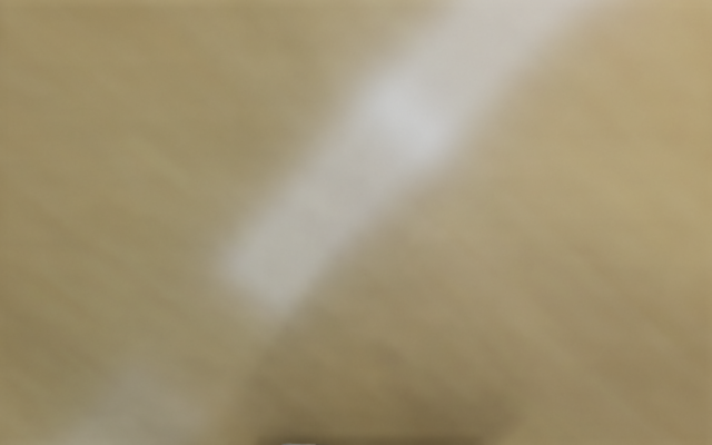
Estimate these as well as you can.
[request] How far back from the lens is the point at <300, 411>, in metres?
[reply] Roughly 0.092m from the viewpoint.
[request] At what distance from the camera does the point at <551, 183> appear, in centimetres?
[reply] Looks like 8.0cm.
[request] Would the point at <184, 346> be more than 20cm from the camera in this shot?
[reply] No.
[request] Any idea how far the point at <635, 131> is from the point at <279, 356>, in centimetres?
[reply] approx 5.1cm
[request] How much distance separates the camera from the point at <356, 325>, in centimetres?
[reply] Depth: 8.7cm.
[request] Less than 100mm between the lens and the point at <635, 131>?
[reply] Yes.
